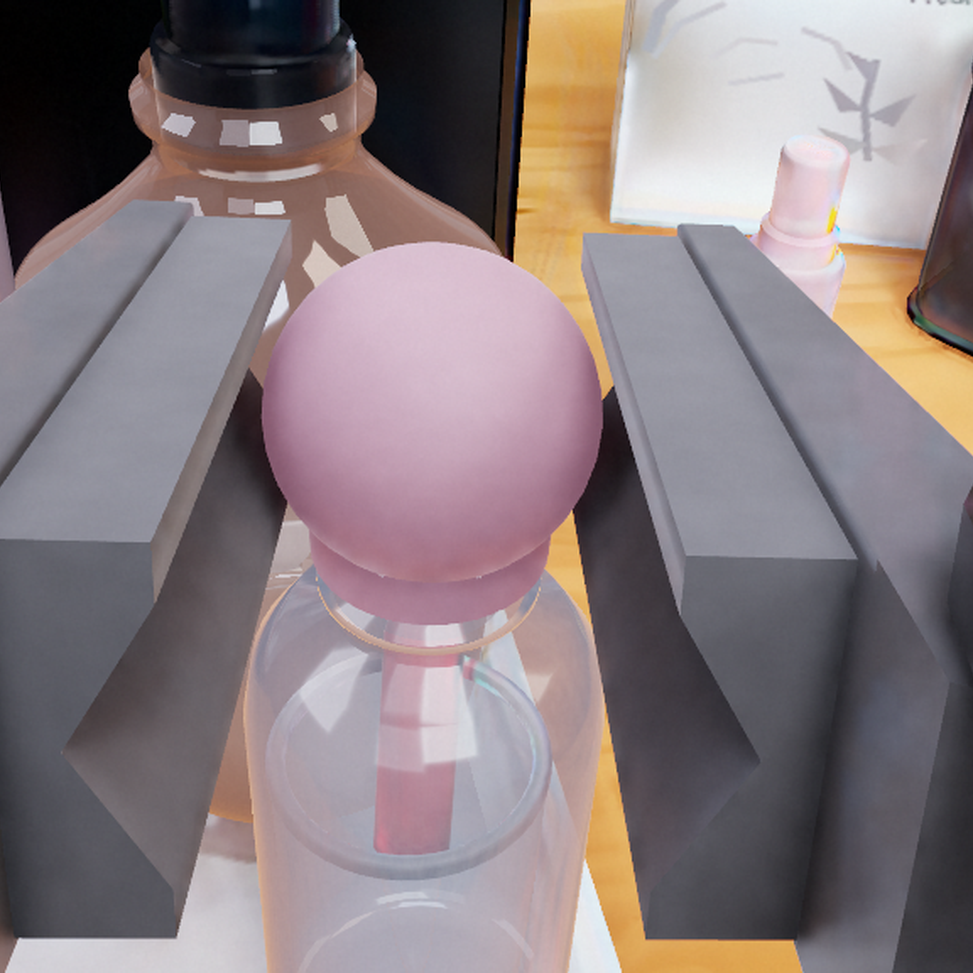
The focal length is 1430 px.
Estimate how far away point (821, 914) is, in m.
0.066
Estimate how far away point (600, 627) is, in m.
0.092
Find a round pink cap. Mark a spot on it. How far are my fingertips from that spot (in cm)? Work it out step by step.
Where the fingertips would meet: at (435, 361), depth ≈ 11.3 cm
Round pink cap: at (460, 448), depth ≈ 9.5 cm
Ahead = object depth - fingertip depth = 9.5 - 11.3 = -1.8 cm
Right of the fingertips ≈ 0.3 cm
Down from the fingertips ≈ 0.7 cm
Total distance = √(ahead² + right² + down²) = √((-1.8)² + 0.3² + 0.7²) = 2.0 cm
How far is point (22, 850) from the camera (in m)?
0.065
